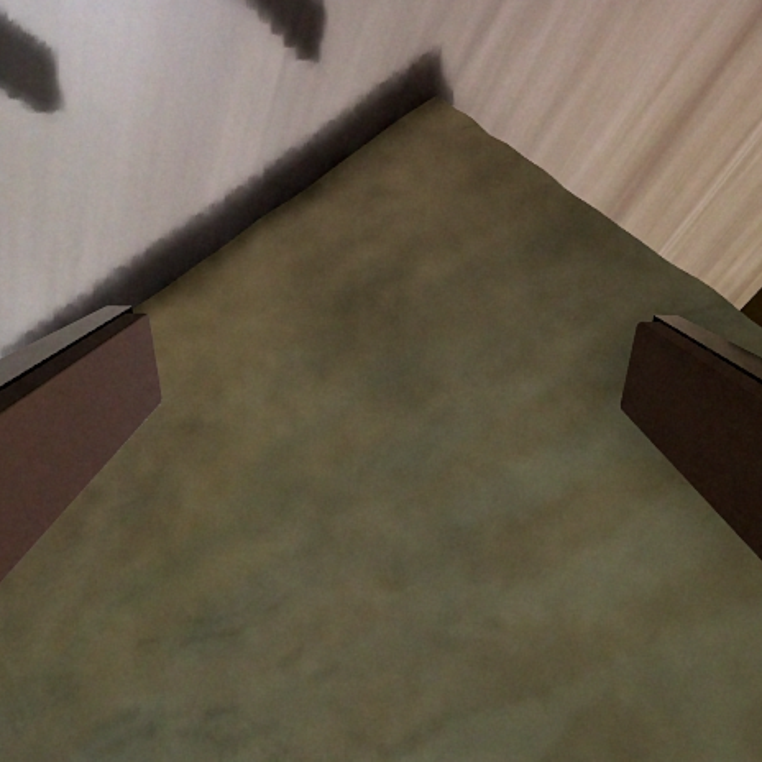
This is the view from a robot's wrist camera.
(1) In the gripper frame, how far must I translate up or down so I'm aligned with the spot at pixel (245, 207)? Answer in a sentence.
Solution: The up/down offset of the spot at pixel (245, 207) from the tool axis, in the tool frame, is 1.3 centimetres up.
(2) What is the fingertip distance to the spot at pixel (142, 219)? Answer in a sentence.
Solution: The fingertips are 12.9 centimetres from the spot at pixel (142, 219).
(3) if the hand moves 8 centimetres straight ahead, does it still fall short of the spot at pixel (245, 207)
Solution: yes
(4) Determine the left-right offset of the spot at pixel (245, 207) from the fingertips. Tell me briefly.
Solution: About 5.0 centimetres left.
